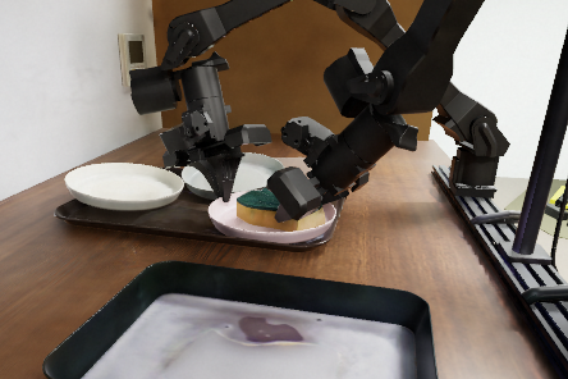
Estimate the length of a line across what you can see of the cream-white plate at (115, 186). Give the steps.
Physical size ≈ 18.2 cm
Edge pixels: (66, 186), (182, 186)
Apparent size = 182 - 66 = 116 px
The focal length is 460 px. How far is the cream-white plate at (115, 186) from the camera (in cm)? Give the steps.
Distance = focal length · physical size / apparent size = 460 · 18.2 / 116 = 72.2 cm
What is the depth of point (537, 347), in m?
0.421
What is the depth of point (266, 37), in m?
1.261
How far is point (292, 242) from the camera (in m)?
0.605
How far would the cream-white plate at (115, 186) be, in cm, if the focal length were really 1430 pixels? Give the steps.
Distance = focal length · physical size / apparent size = 1430 · 18.2 / 116 = 224.4 cm
